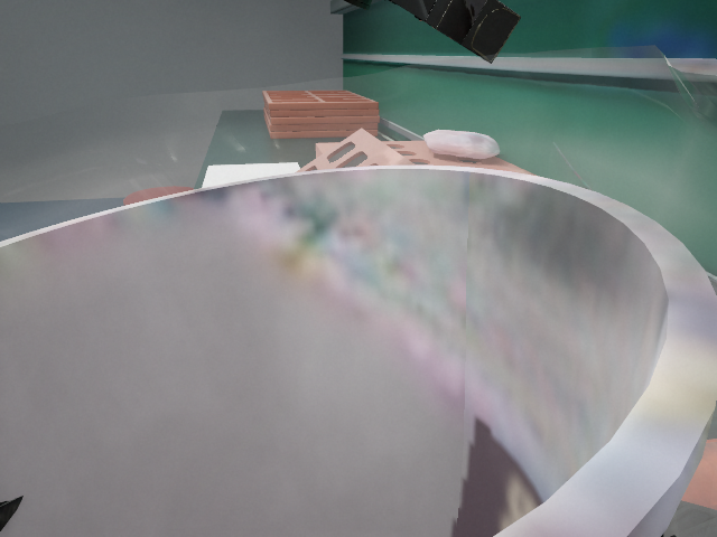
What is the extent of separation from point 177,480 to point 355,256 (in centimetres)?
6.3

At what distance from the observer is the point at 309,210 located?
11.0 centimetres

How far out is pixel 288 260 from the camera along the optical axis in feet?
0.372

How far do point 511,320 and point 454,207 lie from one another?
24 mm

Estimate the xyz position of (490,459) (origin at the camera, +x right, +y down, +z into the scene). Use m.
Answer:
(0.028, 0.041, 0.103)

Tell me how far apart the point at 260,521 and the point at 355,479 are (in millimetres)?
27

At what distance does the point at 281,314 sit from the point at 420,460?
5.1 centimetres

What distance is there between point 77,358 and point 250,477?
0.052m

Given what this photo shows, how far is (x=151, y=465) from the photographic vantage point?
0.330ft

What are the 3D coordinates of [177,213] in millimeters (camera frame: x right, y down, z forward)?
(-39, -12, 103)

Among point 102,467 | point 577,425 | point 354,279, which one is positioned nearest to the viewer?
point 577,425

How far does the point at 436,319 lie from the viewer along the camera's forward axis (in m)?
0.106

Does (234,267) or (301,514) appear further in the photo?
(301,514)

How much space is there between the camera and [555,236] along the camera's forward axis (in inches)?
2.90

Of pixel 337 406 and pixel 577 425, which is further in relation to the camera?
pixel 337 406

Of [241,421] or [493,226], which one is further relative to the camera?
[241,421]

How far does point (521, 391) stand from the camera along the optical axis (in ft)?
0.291

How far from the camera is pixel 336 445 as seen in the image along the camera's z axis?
129 millimetres

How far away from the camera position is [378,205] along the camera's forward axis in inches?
4.16

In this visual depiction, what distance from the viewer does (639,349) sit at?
49 millimetres

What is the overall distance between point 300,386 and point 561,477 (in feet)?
0.214

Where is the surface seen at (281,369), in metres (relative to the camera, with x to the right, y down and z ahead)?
(-0.019, 0.025, 0.119)

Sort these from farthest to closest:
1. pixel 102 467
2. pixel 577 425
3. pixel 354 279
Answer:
pixel 354 279, pixel 102 467, pixel 577 425
